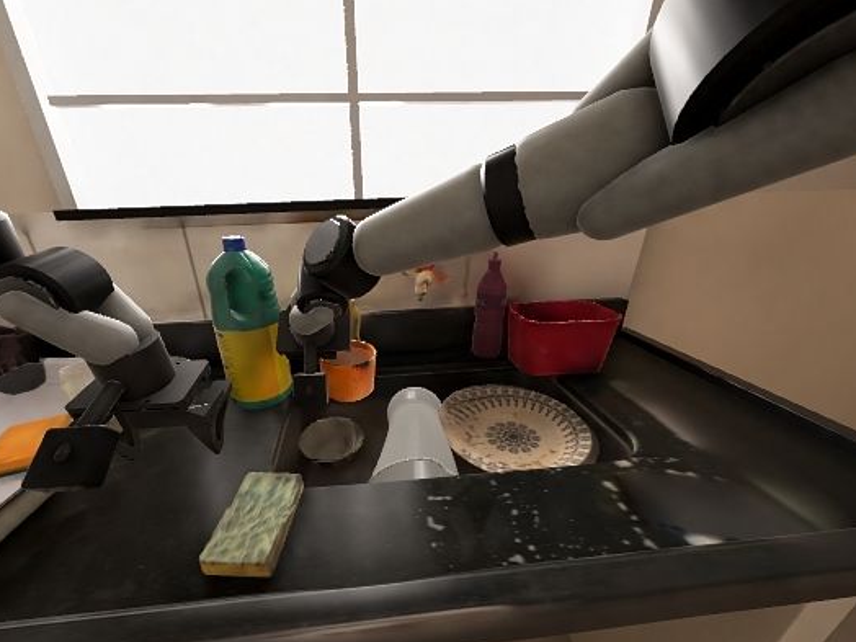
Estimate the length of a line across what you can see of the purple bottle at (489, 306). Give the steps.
Real size: about 18.7 cm
Opposite edges: (483, 357), (494, 273)
Size in the image = sqrt((494 - 483)^2 + (357 - 273)^2) = 85 px
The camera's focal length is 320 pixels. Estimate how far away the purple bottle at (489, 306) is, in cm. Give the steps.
Depth = focal length * real size / size in the image = 320 * 18.7 / 85 = 70.4 cm
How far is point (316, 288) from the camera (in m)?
0.333
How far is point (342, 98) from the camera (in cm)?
62.3
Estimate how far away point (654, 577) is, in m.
0.284
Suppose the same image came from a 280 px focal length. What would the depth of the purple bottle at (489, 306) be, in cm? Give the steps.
Depth = focal length * real size / size in the image = 280 * 18.7 / 85 = 61.6 cm
